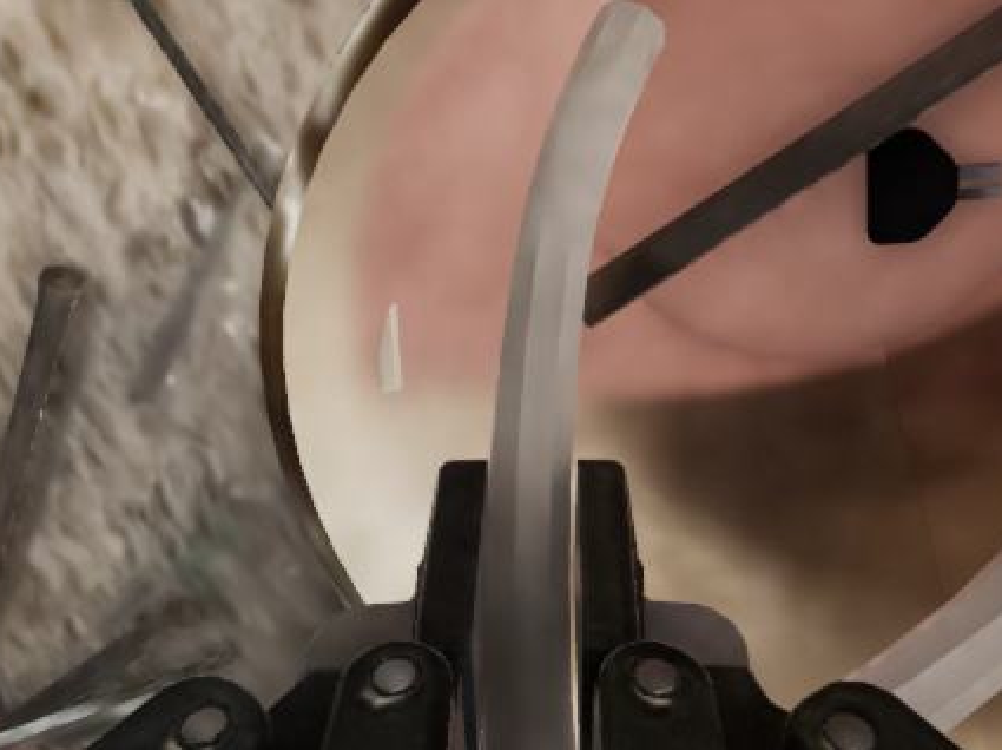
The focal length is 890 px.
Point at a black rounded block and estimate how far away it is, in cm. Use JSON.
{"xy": [908, 206], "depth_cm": 30.2}
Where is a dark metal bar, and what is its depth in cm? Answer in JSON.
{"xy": [873, 114], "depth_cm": 27.8}
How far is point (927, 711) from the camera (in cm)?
12.3
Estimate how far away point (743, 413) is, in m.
0.315
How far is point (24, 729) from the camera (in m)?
0.560
